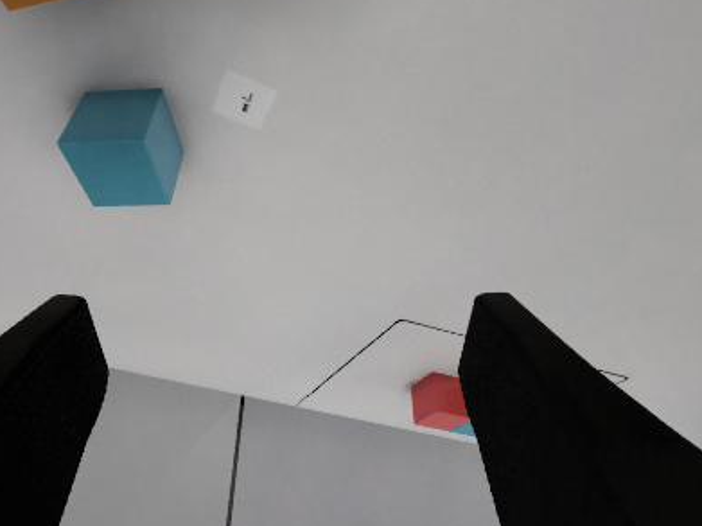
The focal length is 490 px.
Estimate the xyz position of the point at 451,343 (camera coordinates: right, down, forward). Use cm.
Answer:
(8.5, 7.0, 43.9)

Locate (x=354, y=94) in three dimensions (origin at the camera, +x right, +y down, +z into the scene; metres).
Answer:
(0.000, -0.081, 0.239)

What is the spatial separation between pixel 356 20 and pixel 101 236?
218 mm

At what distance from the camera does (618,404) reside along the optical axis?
0.065 m

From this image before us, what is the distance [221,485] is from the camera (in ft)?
1.539

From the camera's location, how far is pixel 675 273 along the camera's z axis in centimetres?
35.9

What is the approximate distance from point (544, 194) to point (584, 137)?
0.041 metres

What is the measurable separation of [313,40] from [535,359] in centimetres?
18.8

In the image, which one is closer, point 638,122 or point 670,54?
point 670,54

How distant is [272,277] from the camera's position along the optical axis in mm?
358

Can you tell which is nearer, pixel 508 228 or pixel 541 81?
pixel 541 81

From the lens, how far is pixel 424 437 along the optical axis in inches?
24.52

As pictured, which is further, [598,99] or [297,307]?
[297,307]

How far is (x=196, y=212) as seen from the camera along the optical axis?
302mm

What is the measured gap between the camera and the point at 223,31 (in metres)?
0.212

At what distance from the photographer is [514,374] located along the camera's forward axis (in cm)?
7.6

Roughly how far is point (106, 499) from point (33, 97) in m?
0.347
